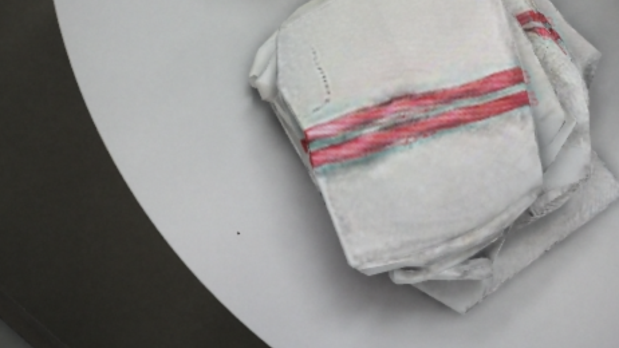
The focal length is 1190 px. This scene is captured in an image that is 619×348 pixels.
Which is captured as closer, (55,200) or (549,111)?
(549,111)

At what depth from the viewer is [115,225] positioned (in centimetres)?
156.3

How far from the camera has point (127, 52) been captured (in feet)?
2.773

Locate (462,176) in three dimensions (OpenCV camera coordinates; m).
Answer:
(0.096, 0.001, 0.738)

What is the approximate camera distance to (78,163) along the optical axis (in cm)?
158.1

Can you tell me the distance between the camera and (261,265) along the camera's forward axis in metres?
0.811

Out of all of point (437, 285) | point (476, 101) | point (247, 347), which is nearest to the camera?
point (476, 101)

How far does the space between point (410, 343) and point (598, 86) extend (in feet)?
0.725

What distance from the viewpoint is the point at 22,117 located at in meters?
1.598

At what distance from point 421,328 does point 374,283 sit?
44 mm

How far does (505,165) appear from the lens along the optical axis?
2.419 feet

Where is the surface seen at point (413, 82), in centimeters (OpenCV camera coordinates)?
(6.5, -5.8, 74.4)

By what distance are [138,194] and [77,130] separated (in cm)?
79.1

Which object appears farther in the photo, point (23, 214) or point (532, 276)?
point (23, 214)

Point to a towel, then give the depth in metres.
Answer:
(465, 131), 0.737 metres

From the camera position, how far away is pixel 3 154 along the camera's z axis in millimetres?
1590

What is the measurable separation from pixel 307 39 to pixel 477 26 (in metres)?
0.112

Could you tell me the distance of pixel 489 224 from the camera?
0.745m
